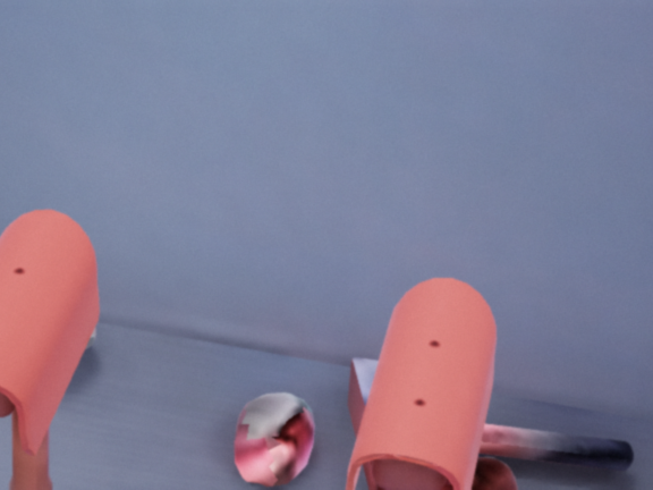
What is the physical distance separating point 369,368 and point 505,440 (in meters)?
0.066

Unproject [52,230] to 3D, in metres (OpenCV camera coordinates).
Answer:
(-0.079, -0.004, 0.600)

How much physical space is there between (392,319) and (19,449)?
0.118 meters

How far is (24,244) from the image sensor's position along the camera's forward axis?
0.593m

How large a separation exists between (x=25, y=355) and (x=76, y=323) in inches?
1.40

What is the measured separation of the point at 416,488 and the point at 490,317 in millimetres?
64

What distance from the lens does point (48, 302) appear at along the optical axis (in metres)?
0.579

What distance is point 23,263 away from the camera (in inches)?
23.06

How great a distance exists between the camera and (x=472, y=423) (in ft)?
1.825

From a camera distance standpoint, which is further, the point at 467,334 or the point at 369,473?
the point at 369,473

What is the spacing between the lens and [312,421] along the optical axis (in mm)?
874

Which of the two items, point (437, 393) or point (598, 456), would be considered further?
point (598, 456)

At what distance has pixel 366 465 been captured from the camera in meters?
0.870

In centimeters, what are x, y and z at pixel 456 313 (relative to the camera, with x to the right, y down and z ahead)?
(3.6, 1.9, 58.1)

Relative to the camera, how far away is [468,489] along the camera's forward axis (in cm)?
56.2

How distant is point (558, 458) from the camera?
87.3 centimetres

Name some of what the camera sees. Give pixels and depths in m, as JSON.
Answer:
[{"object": "salmon-pink shell", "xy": [433, 351], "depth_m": 0.566}]

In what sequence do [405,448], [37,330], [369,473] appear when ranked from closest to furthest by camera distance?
[405,448]
[37,330]
[369,473]
